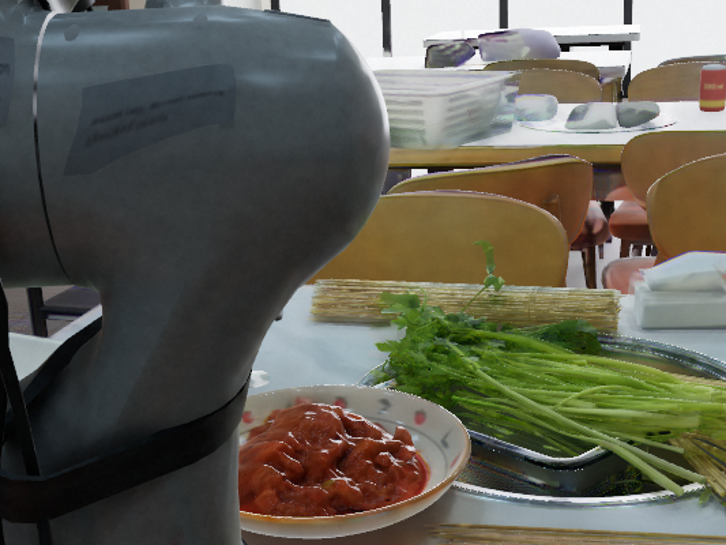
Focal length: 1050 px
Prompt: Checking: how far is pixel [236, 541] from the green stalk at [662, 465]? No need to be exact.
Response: 0.46 m

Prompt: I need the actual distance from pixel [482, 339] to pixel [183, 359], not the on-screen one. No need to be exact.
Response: 0.68 m

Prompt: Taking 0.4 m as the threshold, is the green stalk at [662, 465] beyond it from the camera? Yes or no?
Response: Yes

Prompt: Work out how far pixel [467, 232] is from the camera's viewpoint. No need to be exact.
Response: 1.57 m

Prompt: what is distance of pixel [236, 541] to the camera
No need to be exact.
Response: 0.46 m

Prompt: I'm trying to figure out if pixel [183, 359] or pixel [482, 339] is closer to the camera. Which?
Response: Pixel [183, 359]

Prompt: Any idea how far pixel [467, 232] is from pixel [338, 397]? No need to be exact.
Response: 0.68 m

